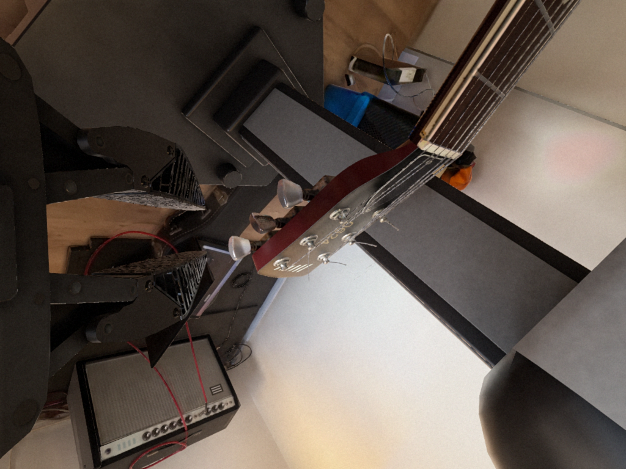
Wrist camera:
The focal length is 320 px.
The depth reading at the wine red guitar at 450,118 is 16cm.
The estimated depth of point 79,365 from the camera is 128cm.
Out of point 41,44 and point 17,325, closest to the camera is point 17,325.
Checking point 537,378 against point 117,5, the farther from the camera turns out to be point 117,5.
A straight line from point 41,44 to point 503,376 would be 74cm long.
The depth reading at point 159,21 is 58cm.
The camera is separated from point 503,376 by 17cm.
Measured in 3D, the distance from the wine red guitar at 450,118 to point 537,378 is 13cm.
